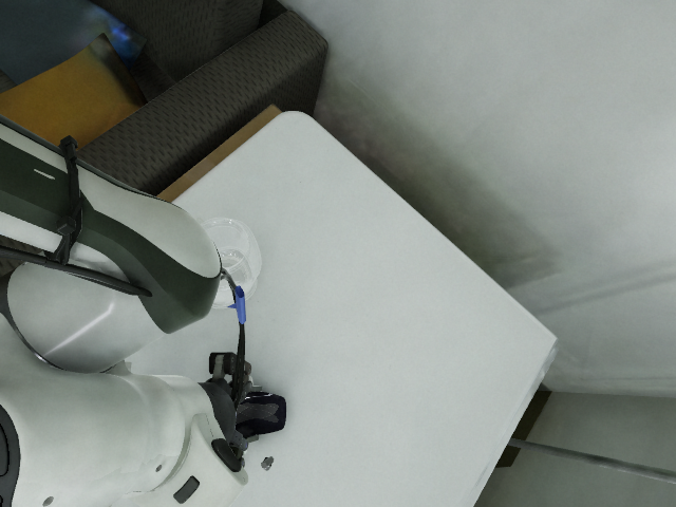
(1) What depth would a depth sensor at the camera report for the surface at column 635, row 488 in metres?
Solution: 0.812 meters
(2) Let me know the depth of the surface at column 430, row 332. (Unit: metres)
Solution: 0.619 meters
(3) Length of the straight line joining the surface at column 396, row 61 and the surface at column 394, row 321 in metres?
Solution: 0.483 meters
